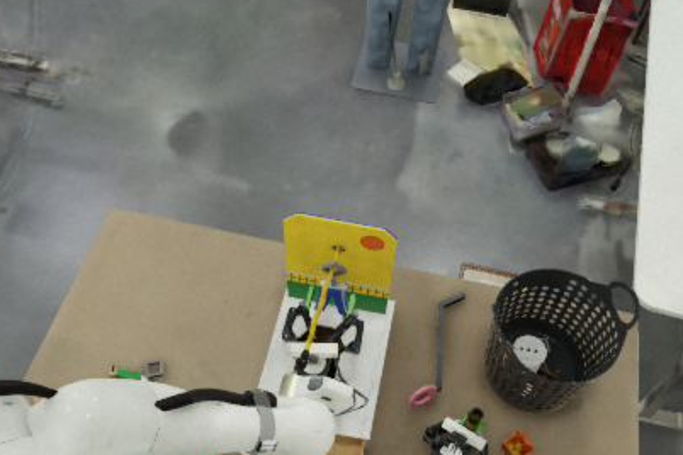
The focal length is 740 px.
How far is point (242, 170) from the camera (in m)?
2.896
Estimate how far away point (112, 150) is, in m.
2.888
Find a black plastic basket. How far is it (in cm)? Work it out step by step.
Pixel: (563, 343)
Edge pixels: (545, 413), (572, 273)
Span in pixels = √((572 - 545)² + (413 - 273)²) = 143 px
Real span ≈ 28.3 cm
Depth = focal length × real span / span in pixels = 740 × 28.3 / 143 = 146.4 cm
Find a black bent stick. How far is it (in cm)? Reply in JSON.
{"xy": [440, 314], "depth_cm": 158.4}
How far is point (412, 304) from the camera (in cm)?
160.8
